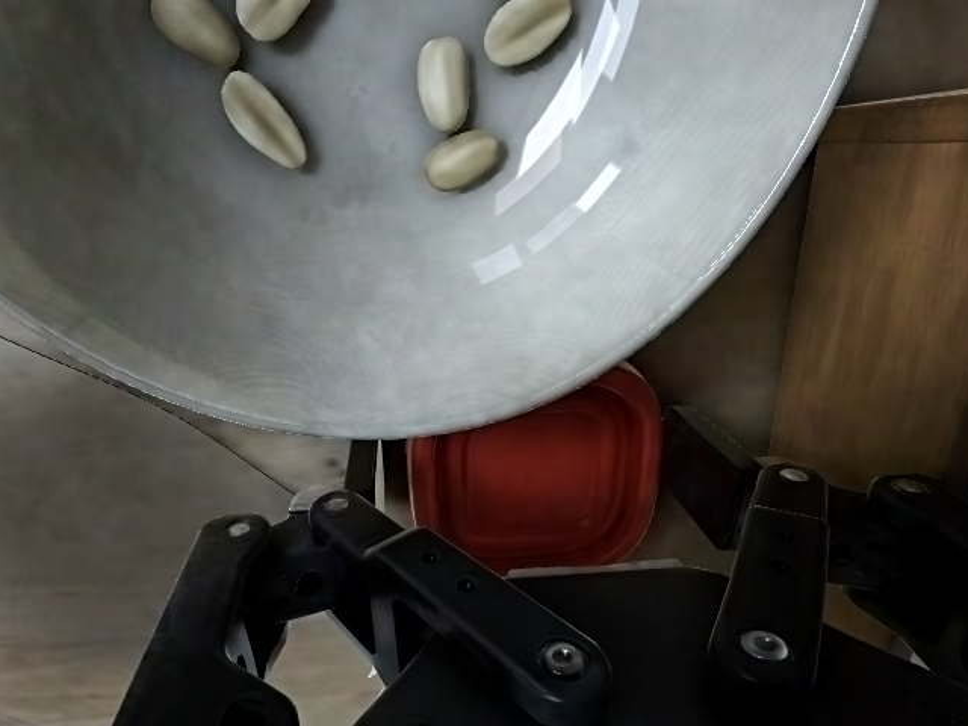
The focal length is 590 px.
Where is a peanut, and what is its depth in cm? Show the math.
Location: (436, 79)
Endpoints: (417, 84), (468, 84)
Span in the image = 468 - 417 = 51 px
Actual span: about 1.0 cm
Depth = focal length * actual span / span in the image = 590 * 1.0 / 51 = 11.6 cm
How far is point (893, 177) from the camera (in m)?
0.115
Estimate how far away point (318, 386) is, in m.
0.114
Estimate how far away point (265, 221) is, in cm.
12.7
